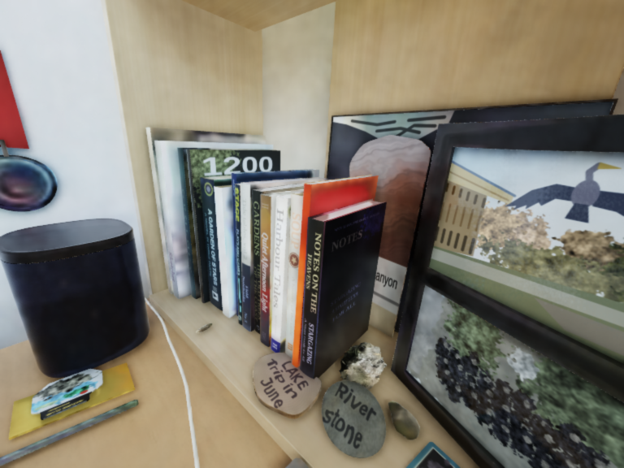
Operator: From the white book at pixel <223, 233>, how far is the tall book at pixel <166, 164>?
1: 5.3 inches
2: 7.5 inches
Robot: 1
Operator: How far off is the gray flat stone at pixel <351, 403> from whoever took this picture?
1: 10.5 inches
2: 3.9 inches
3: 2.4 inches
4: 6.4 inches
Robot: 1
Operator: Give the depth of the tall book at pixel <166, 164> relative to the camera.
1: 15.1 inches
2: 8.8 inches
3: 25.8 inches
Robot: 1
